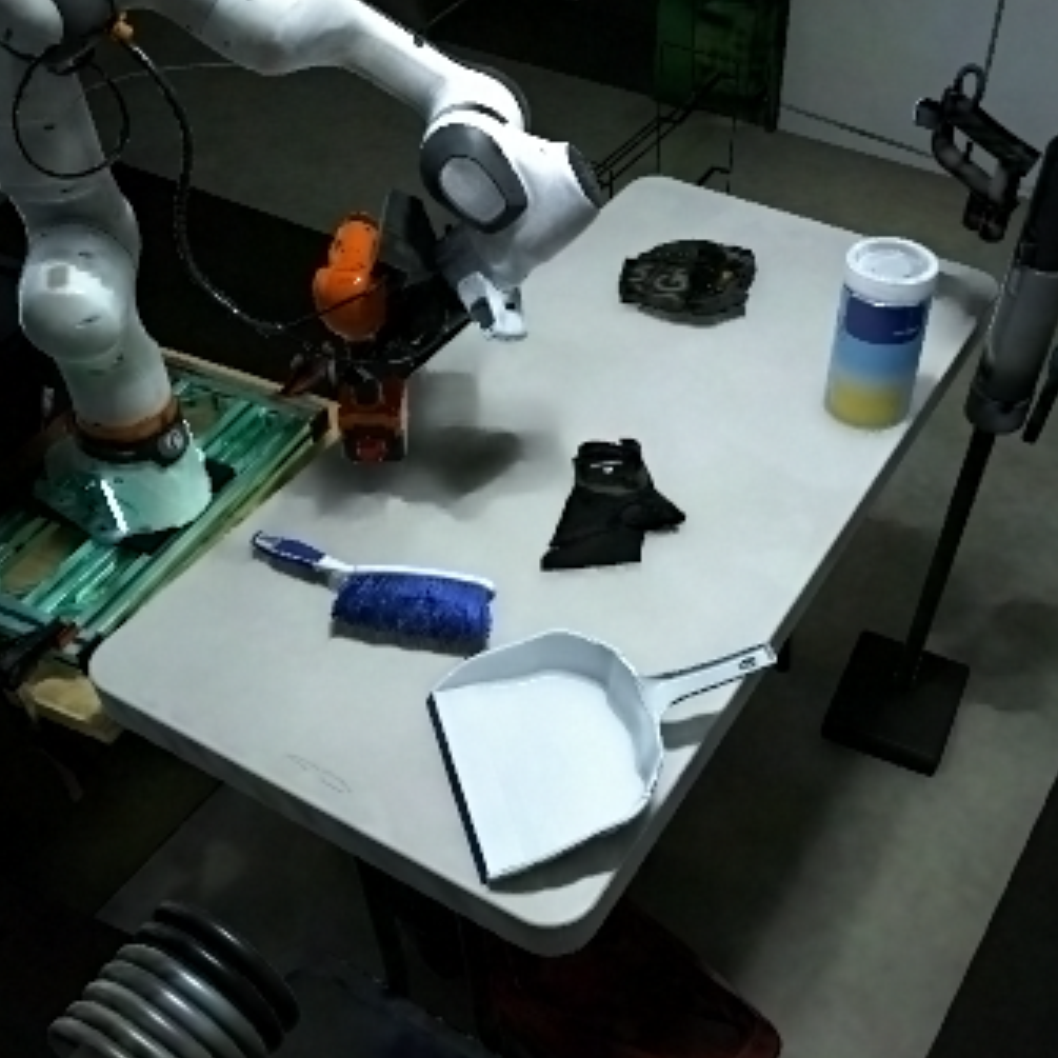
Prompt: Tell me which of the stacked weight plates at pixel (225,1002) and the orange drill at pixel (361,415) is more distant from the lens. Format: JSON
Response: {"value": "orange drill"}

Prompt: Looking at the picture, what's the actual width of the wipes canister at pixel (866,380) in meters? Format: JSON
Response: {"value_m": 0.11}

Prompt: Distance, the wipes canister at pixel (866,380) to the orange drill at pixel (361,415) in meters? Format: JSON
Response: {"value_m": 0.60}

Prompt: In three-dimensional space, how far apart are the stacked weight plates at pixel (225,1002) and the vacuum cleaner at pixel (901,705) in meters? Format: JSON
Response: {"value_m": 1.67}

